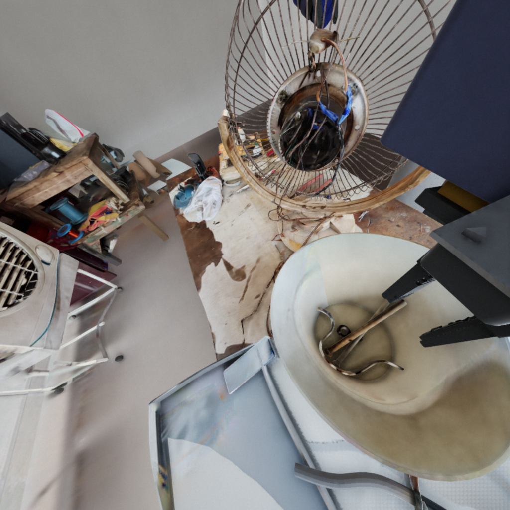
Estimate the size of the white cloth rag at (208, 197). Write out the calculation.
Real size ≈ 21.0 cm
Endpoints: (193, 222), (220, 179)
Apparent size = √((220 − 193)² + (222 − 179)²) = 51 px
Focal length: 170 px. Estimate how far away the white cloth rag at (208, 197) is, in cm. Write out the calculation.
Depth = focal length × real size / apparent size = 170 × 21.0 / 51 = 70.0 cm
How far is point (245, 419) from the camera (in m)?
0.173
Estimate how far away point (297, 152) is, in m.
0.275
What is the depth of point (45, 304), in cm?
94.5
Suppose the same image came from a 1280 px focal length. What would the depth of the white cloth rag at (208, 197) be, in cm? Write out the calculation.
Depth = focal length × real size / apparent size = 1280 × 21.0 / 51 = 527.1 cm
